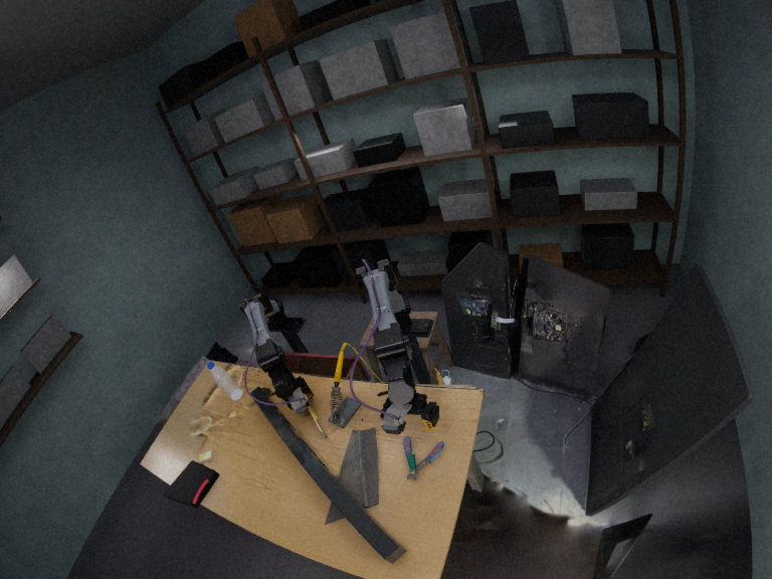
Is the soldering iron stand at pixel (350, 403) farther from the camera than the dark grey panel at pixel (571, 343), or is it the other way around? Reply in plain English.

Farther: the dark grey panel

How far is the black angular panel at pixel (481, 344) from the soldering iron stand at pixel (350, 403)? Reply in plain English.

About 41.1 inches.

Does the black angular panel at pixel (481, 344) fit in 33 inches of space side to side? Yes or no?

Yes.

